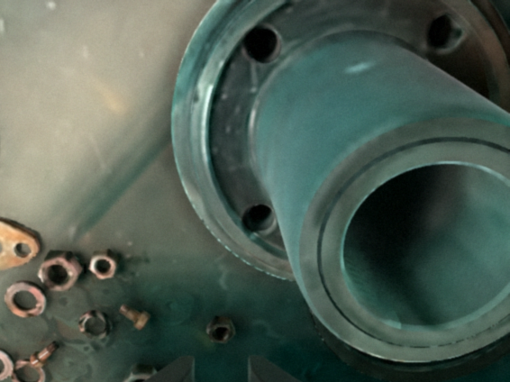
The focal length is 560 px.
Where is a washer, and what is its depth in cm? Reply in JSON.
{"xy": [24, 312], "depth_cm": 19.3}
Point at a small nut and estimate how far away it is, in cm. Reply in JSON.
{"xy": [217, 319], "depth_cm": 19.3}
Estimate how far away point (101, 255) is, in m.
0.181
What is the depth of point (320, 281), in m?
0.091
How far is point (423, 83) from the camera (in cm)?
9.3
